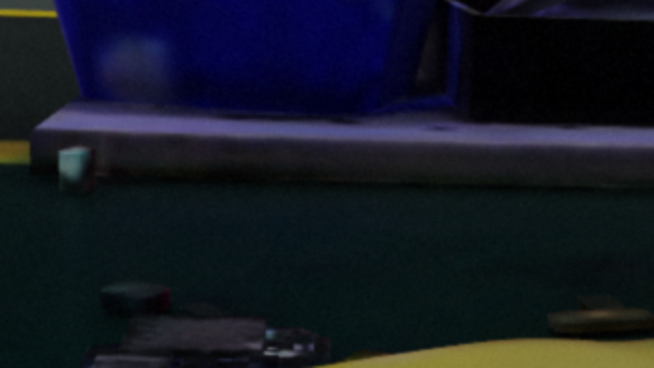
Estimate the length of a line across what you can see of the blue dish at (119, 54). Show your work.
Real size: about 10.3 cm
Opposite edges: (59, 22), (426, 38)
Size in pixels = sqrt((426 - 59)^2 + (38 - 22)^2) = 367 px
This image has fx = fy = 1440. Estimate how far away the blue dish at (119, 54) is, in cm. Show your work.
Depth = focal length * real size / size in pixels = 1440 * 10.3 / 367 = 40.4 cm
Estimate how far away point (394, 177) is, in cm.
35.2
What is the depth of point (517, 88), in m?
0.381
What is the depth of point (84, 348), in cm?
21.5
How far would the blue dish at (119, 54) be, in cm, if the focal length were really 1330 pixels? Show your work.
Depth = focal length * real size / size in pixels = 1330 * 10.3 / 367 = 37.3 cm
